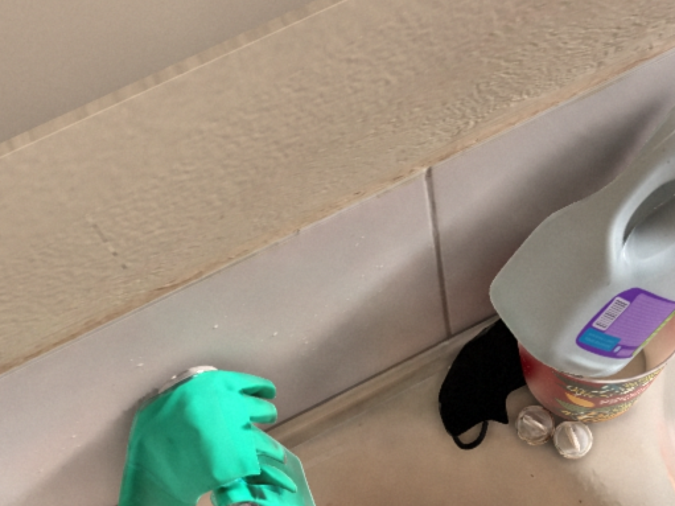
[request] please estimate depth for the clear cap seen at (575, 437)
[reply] The clear cap seen at (575, 437) lies at roughly 979 millimeters from the camera.
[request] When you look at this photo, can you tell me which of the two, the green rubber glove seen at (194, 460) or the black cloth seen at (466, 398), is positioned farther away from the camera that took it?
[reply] In terms of distance to the camera, between the green rubber glove seen at (194, 460) and the black cloth seen at (466, 398) the larger belongs to the black cloth.
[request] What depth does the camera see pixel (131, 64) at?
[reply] The camera depth at pixel (131, 64) is 560 millimeters.
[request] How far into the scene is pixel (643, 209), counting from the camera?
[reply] The range from the camera to pixel (643, 209) is 775 millimeters.
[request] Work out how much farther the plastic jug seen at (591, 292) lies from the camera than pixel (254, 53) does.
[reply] Subtracting the depth of pixel (254, 53) from that of the plastic jug seen at (591, 292) gives 210 millimeters.
